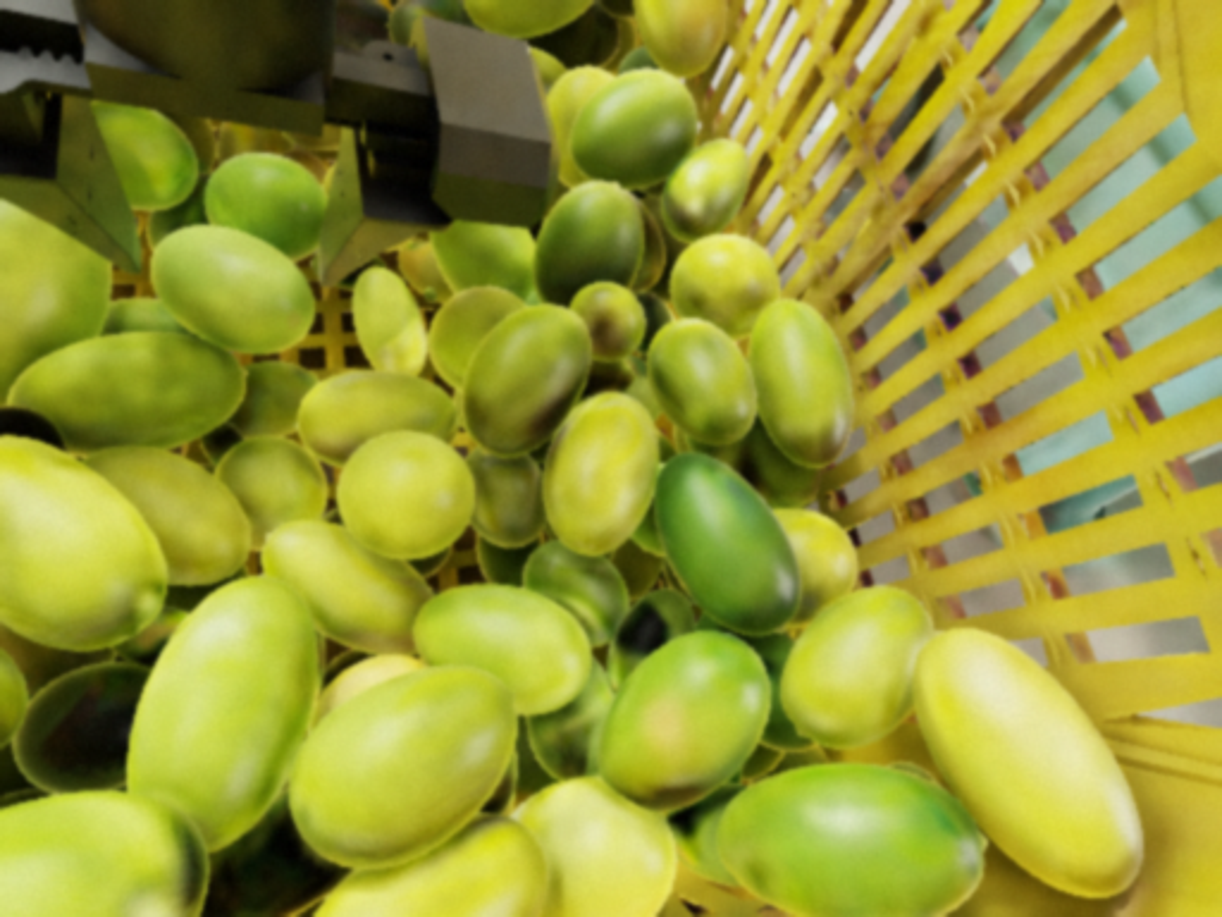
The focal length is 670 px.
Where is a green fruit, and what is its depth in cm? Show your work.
Pixel: (249, 297)
Edge pixels: (153, 254), (311, 324)
Size in the image = √((311 - 153)² + (324 - 254)²) = 173 px
Actual size ≈ 6.0 cm
Depth = focal length × actual size / size in the image = 670 × 6.0 / 173 = 23.2 cm
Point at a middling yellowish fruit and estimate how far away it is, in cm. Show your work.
Pixel: (994, 751)
Edge pixels: (966, 811), (1085, 715)
Size in the image = √((1085 - 966)² + (811 - 715)²) = 153 px
Actual size ≈ 3.6 cm
Depth = focal length × actual size / size in the image = 670 × 3.6 / 153 = 15.8 cm
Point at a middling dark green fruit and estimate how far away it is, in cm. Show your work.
Pixel: (707, 548)
Edge pixels: (668, 459), (782, 631)
Size in the image = √((782 - 668)² + (631 - 459)²) = 206 px
Actual size ≈ 6.5 cm
Depth = focal length × actual size / size in the image = 670 × 6.5 / 206 = 21.1 cm
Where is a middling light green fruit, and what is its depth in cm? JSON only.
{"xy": [256, 700], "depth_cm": 16.1}
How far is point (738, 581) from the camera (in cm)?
19.8
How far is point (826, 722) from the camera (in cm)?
18.5
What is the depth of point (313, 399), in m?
0.230
